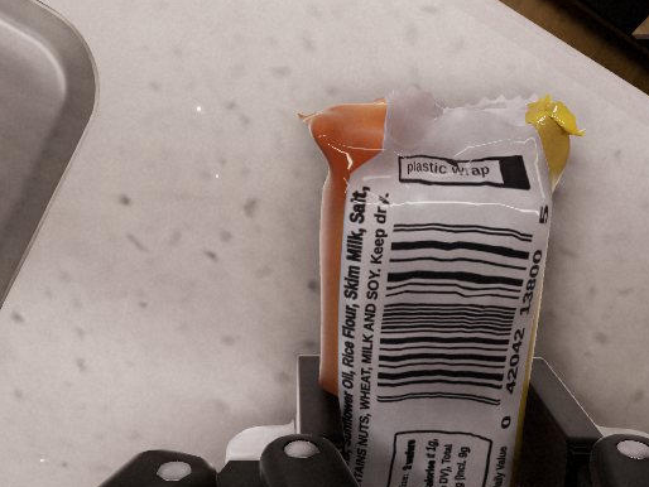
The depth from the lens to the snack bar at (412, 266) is 13.6 cm.
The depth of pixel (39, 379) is 16.5 cm.
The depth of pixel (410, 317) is 13.8 cm.
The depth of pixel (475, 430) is 14.3 cm.
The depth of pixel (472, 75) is 15.3 cm.
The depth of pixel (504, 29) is 15.1 cm.
